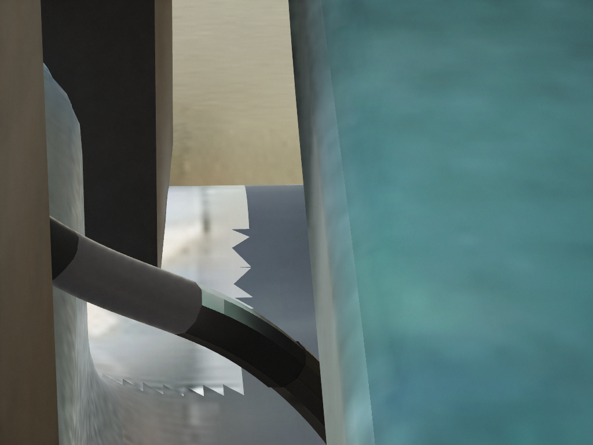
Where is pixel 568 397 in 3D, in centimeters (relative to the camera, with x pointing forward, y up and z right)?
(17.4, -1.5, 2.4)

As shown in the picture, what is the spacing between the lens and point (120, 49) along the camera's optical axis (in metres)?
0.758

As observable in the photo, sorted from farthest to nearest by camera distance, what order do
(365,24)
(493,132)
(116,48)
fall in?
(116,48), (365,24), (493,132)

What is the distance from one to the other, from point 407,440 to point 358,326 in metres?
0.021

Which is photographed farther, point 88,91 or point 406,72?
point 88,91

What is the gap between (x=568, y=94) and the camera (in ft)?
0.742

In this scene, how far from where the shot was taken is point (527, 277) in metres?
0.191

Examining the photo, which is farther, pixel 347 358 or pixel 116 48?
pixel 116 48

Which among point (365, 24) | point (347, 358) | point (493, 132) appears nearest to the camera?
point (347, 358)

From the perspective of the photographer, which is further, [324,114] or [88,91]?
[88,91]

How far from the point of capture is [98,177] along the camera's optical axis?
786 mm

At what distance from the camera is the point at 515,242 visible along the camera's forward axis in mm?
197

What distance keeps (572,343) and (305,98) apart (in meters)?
0.079

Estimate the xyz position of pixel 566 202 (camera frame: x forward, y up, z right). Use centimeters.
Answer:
(20.4, 0.2, 2.8)

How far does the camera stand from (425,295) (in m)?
0.188

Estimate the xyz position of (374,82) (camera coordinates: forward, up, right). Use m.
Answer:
(0.228, 0.016, 0.009)

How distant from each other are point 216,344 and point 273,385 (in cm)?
2.5

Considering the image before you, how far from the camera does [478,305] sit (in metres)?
0.186

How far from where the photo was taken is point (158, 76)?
0.787 m

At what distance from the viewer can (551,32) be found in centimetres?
24.1

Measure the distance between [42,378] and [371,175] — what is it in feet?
0.578

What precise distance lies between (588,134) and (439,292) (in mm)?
38
